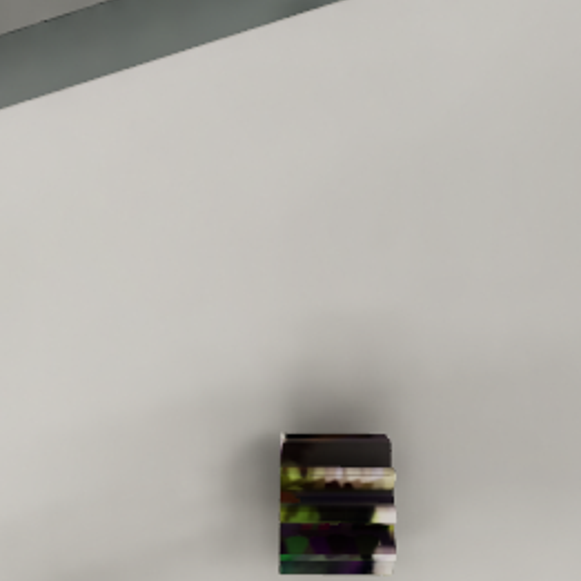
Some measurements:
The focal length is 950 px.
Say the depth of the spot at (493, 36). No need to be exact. 22 centimetres
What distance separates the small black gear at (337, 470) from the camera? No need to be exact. 21 centimetres
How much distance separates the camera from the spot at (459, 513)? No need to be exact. 24 centimetres
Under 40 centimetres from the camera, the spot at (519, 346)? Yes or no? Yes
